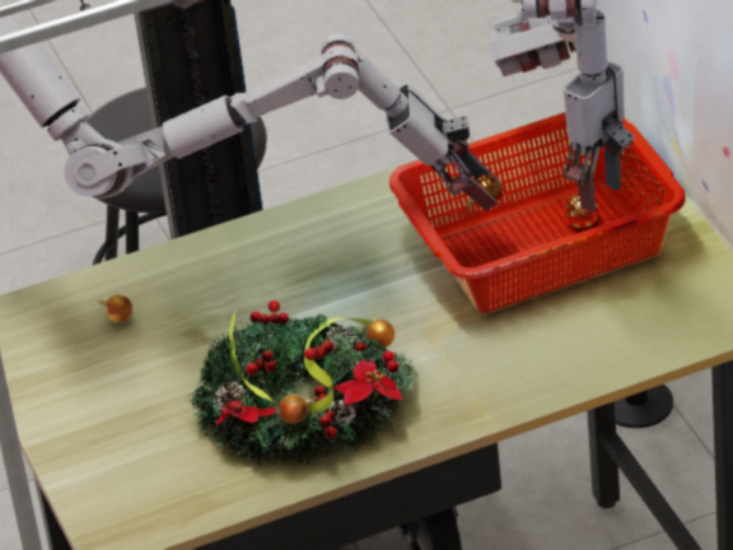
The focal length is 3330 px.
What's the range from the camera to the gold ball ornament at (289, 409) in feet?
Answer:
14.3 feet
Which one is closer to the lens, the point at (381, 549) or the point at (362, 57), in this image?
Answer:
the point at (362, 57)
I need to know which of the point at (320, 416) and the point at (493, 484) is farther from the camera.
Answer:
the point at (493, 484)
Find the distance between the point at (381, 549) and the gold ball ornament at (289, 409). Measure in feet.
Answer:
3.4 feet
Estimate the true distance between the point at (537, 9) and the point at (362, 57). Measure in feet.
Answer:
1.0 feet
